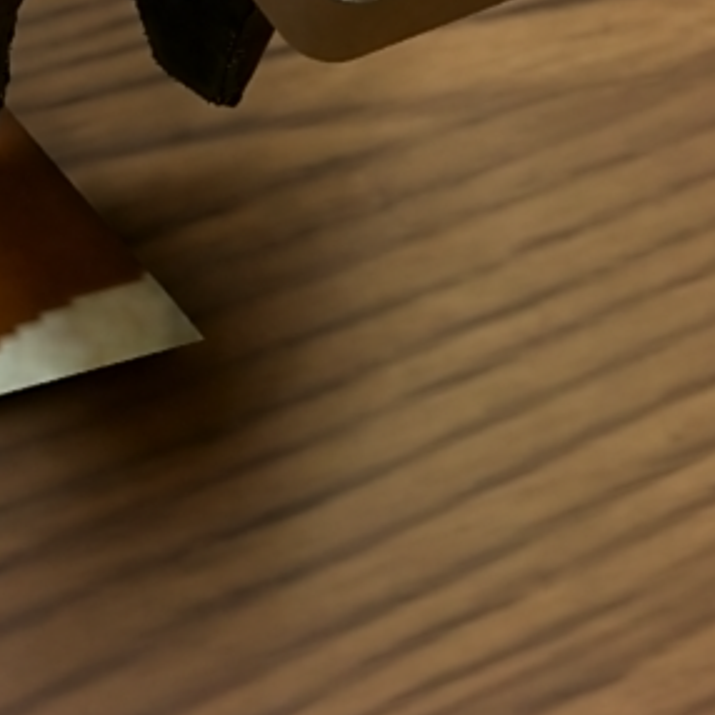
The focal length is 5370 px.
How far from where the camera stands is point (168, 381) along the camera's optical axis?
0.69 meters

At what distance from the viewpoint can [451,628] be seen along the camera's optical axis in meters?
0.68

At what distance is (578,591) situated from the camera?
68.9cm

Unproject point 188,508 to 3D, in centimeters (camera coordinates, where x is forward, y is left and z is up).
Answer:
(67.9, 2.1, -1.9)

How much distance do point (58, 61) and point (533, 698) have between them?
0.361 ft

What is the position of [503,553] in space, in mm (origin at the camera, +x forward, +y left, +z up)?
(689, -19, -25)

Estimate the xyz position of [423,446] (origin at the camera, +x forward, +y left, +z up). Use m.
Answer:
(0.696, -0.009, -0.011)

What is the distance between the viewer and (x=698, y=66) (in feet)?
2.46

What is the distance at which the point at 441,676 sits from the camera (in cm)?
67.5

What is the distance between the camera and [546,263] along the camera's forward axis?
72.0 cm

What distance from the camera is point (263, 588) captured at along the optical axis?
0.68 meters

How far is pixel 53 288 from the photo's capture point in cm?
68.2

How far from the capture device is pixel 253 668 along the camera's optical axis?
668 millimetres

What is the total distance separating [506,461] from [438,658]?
34mm

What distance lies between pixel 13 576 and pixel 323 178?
8.2 cm
